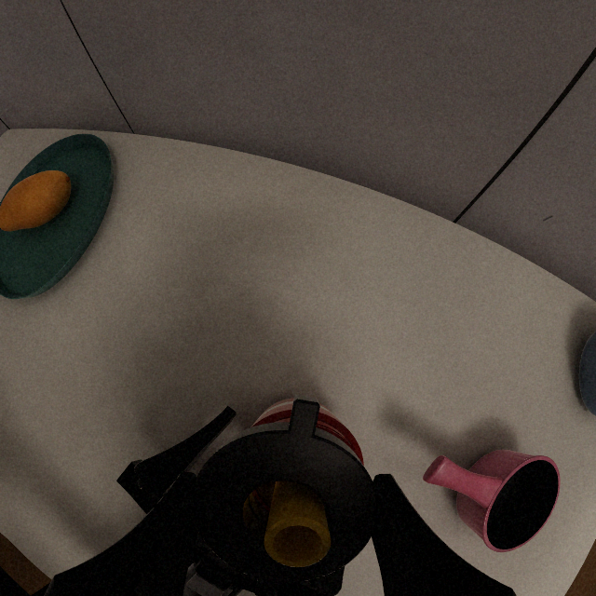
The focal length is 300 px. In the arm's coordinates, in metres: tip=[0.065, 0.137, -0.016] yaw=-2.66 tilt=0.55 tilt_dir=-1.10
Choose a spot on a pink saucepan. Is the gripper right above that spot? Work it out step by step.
Pink saucepan: pixel (500, 511)
Spot straight below the gripper: (287, 471)
Offset right in the image ≈ 0.202 m
Offset up in the image ≈ -0.103 m
Image right, in the arm's axes = (cos(yaw), sin(yaw)) = (cos(-2.66), sin(-2.66)) = (-0.886, -0.463)
Image up, in the arm's axes = (-sin(yaw), cos(yaw)) = (0.463, -0.886)
Move = offset right * image right + offset up * image up = 0.202 * (-0.886, -0.463) + (-0.103) * (0.463, -0.886) = (-0.227, -0.002) m
New position = tip + move = (0.065, 0.137) + (-0.227, -0.002) = (-0.162, 0.135) m
Length of the move = sqrt((-0.227)^2 + (-0.002)^2) = 0.227 m
Lined up (within 0.02 m)? 0.227 >= 0.02, so no
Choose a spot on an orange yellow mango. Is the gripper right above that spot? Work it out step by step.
Orange yellow mango: pixel (15, 210)
Spot straight below the gripper: (287, 471)
Offset right in the image ≈ -0.302 m
Offset up in the image ≈ 0.192 m
Image right, in the arm's axes = (cos(yaw), sin(yaw)) = (cos(-2.66), sin(-2.66)) = (-0.886, -0.463)
Image up, in the arm's axes = (-sin(yaw), cos(yaw)) = (0.463, -0.886)
Move = offset right * image right + offset up * image up = -0.302 * (-0.886, -0.463) + 0.192 * (0.463, -0.886) = (0.356, -0.030) m
New position = tip + move = (0.065, 0.137) + (0.356, -0.030) = (0.421, 0.107) m
Length of the move = sqrt(0.356^2 + (-0.030)^2) = 0.357 m
Lined up (within 0.02 m)? 0.357 >= 0.02, so no
